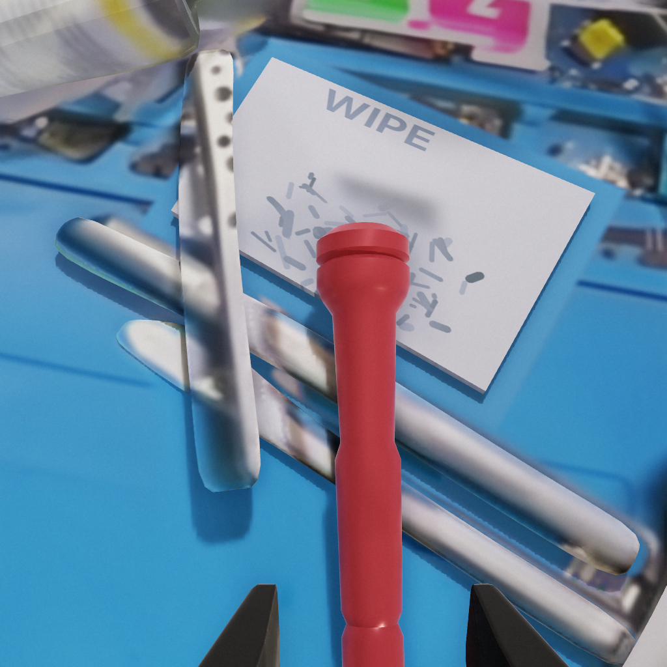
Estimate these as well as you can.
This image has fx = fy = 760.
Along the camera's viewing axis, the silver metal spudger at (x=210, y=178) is 15.0 cm out.
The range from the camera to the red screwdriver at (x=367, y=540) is 12.0 cm.
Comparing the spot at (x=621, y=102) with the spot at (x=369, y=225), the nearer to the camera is the spot at (x=369, y=225).
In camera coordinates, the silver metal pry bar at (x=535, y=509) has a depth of 13.0 cm.
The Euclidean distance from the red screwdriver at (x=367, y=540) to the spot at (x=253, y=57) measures 10.6 cm.
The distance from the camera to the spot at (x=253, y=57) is 16.6 cm.
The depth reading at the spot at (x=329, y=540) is 13.4 cm.
